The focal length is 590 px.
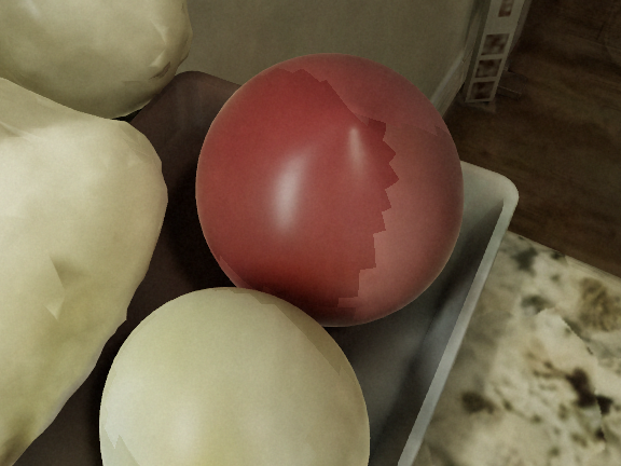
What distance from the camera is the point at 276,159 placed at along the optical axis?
173 millimetres

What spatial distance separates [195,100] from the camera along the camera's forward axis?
0.29 metres

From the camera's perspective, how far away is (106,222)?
184 millimetres

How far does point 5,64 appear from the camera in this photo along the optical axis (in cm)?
25.0

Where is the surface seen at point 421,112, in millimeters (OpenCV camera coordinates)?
(35, -38, 187)

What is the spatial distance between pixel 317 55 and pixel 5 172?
0.10 m

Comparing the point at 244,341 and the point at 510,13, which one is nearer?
the point at 244,341

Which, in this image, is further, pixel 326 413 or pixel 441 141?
pixel 441 141

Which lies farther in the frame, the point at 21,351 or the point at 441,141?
the point at 441,141

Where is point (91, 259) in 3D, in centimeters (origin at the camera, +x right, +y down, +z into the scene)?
(-6.6, 0.8, 17.8)

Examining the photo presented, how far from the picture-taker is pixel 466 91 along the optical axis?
1.58 m

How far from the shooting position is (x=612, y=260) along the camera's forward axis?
132.0 cm

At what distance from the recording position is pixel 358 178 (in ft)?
0.56

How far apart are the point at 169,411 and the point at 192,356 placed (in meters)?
0.01

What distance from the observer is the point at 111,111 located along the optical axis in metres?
0.28

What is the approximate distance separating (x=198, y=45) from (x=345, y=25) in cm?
32.2

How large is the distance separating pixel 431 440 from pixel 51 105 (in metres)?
0.18

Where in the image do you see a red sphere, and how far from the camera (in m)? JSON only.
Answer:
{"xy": [301, 194], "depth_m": 0.170}
